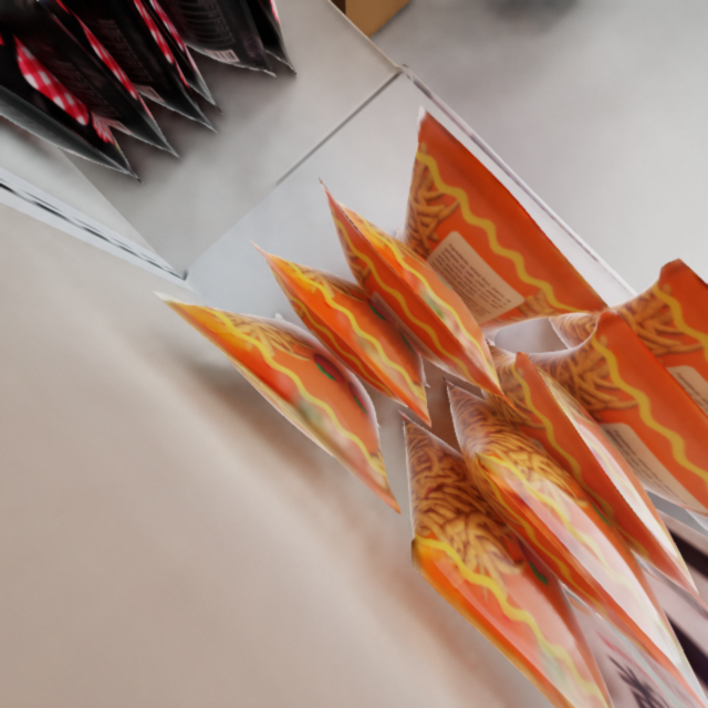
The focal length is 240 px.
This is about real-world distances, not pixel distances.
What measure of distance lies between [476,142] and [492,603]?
0.432 metres

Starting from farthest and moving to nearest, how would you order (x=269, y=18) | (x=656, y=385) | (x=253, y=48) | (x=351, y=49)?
(x=351, y=49) → (x=253, y=48) → (x=269, y=18) → (x=656, y=385)

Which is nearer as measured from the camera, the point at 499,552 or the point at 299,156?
the point at 499,552

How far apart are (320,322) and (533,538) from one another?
0.156 metres

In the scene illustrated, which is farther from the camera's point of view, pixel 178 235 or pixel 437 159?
pixel 178 235

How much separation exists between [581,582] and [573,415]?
7.9 cm

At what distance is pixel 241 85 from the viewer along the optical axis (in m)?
0.267

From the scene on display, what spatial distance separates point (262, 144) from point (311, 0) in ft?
0.593

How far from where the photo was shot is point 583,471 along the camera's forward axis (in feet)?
0.432

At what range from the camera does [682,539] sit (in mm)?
165

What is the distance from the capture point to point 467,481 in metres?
0.154

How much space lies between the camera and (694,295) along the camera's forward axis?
126mm

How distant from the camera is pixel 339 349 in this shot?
0.138m

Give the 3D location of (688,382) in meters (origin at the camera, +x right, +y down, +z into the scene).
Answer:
(0.209, 0.018, 0.149)

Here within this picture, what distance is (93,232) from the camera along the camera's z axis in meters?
0.168

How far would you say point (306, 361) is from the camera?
0.445 ft

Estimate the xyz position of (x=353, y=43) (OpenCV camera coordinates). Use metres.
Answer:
(-0.001, -0.353, 0.271)
